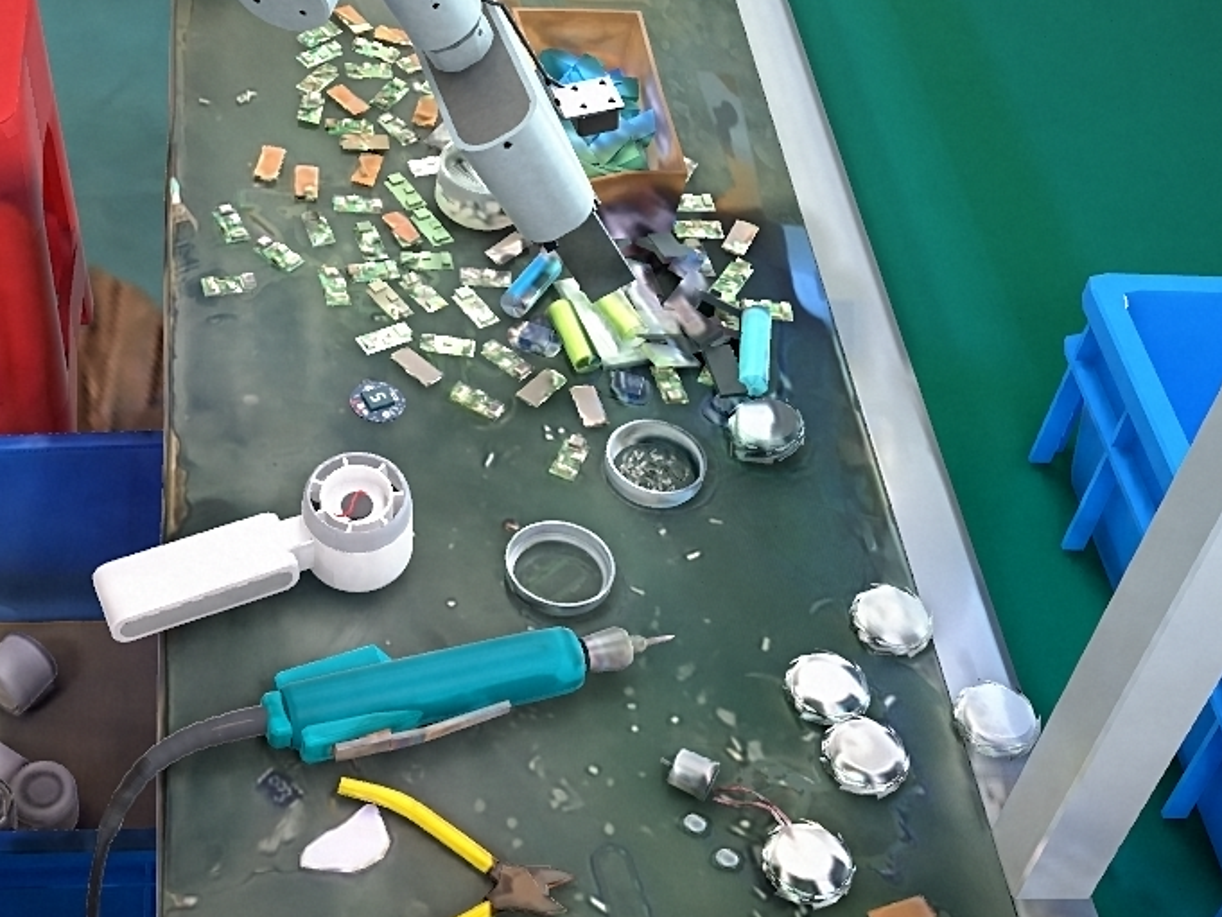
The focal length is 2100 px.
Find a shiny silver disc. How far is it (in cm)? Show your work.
Position in the image: (790, 864)
Edge pixels: (764, 848), (852, 879)
Apparent span = √((852 - 764)² + (879 - 848)²) = 93 px
True span ≈ 4.3 cm
Depth = focal length × true span / apparent span = 2100 × 4.3 / 93 = 97.1 cm
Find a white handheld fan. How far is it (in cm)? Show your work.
Position in the image: (241, 567)
Edge pixels: (102, 607), (412, 503)
Apparent span = √((412 - 102)² + (607 - 503)²) = 327 px
True span ≈ 16.7 cm
Depth = focal length × true span / apparent span = 2100 × 16.7 / 327 = 107.2 cm
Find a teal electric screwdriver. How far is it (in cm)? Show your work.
Position in the image: (307, 713)
Edge pixels: (267, 726), (629, 635)
Apparent span = √((629 - 267)² + (726 - 635)²) = 373 px
True span ≈ 19.3 cm
Depth = focal length × true span / apparent span = 2100 × 19.3 / 373 = 108.7 cm
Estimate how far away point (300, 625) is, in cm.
109.6
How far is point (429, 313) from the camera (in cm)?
128.0
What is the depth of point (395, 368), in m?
1.242
